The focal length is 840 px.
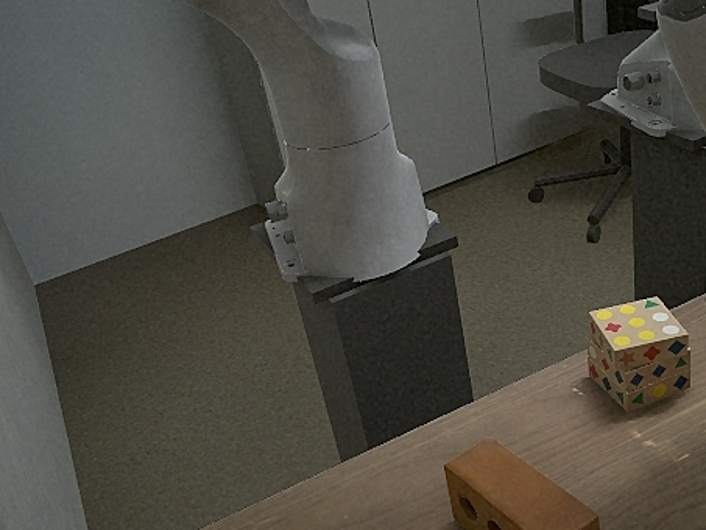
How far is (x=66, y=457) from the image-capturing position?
6.741ft

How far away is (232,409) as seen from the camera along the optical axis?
2200 mm

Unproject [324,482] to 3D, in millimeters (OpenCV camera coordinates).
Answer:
(-21, 162, 624)

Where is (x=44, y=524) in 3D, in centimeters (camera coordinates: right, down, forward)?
(-52.1, 43.9, 144.3)

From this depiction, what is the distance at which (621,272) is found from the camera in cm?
240.4

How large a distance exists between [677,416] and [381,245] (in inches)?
13.91

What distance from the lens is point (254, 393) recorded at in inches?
88.24

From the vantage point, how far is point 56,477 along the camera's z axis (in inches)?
70.25

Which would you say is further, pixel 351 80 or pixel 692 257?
pixel 692 257

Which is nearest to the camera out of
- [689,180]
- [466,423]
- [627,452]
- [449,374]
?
[627,452]

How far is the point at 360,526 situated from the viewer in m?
0.578

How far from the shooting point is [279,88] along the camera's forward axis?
80.1 cm

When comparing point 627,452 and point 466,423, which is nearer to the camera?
point 627,452

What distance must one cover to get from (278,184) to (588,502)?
1.713 feet

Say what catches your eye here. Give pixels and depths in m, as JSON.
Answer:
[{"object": "wooden puzzle cube", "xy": [641, 346], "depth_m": 0.600}]

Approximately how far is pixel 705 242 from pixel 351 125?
0.525 m

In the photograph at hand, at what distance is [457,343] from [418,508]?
37.8 cm

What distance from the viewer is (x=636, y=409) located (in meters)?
0.623
